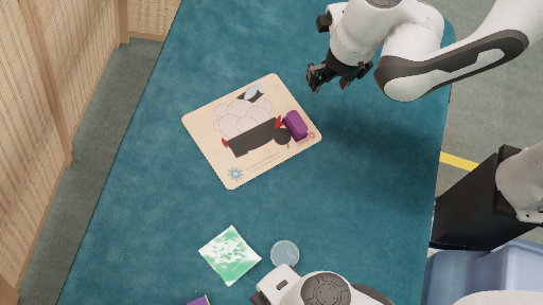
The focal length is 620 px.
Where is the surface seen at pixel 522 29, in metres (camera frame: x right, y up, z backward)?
(0.369, 0.182, -0.912)

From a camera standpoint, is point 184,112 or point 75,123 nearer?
point 184,112

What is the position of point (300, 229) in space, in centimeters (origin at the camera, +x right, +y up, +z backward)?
(6.2, -16.5, -132.7)

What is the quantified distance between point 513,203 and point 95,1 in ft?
4.19

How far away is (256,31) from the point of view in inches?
59.45

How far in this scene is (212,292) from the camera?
4.074ft

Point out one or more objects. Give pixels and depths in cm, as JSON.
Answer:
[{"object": "clear round dish", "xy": [280, 255], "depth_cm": 129.4}, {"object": "green sachet", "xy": [234, 253], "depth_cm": 127.4}, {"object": "purple block", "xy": [296, 121], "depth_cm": 138.2}]

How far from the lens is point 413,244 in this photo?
1357 millimetres

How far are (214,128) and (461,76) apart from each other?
0.58 meters

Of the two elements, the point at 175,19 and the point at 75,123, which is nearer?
the point at 175,19

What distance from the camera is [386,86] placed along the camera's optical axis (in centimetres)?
104.5

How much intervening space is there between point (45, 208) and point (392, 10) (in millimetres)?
1321

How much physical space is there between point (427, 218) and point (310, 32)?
1.755 ft

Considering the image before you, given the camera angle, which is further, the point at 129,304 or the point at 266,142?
the point at 266,142

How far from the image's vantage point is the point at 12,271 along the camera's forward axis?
173.8cm

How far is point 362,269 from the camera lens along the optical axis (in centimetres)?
131.4

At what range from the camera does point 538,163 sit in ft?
4.28

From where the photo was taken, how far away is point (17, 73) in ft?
4.51
